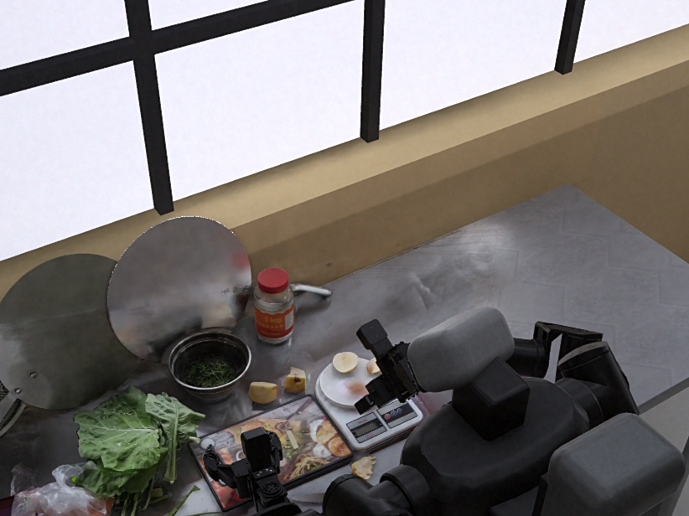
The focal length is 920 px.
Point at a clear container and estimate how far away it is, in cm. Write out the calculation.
Position in the image: (276, 306)
Edges: (254, 314), (293, 313)
Span in the image = sqrt((293 - 254)**2 + (314 - 313)**2) = 39 px
Real span ~ 9.2 cm
Depth = focal length * real span / span in the image = 920 * 9.2 / 39 = 217.0 cm
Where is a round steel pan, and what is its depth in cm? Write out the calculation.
Position in the image: (179, 280)
Edges: (109, 319), (246, 253)
Span in the image = sqrt((246 - 109)**2 + (319 - 253)**2) = 152 px
Real span ~ 35.8 cm
Depth = focal length * real span / span in the image = 920 * 35.8 / 152 = 216.7 cm
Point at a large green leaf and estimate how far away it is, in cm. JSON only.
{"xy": [125, 429], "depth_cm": 191.7}
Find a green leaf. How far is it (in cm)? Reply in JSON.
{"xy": [178, 418], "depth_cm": 193.7}
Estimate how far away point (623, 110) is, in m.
2.71
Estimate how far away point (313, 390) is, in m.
2.13
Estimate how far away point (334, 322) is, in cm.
230.4
